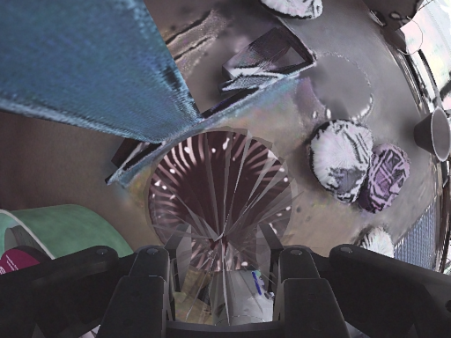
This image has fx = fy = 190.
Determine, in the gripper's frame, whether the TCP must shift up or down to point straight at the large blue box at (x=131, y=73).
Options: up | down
up
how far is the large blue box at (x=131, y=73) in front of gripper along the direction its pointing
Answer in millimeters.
10 mm.
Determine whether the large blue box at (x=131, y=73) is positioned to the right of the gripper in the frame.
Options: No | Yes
No
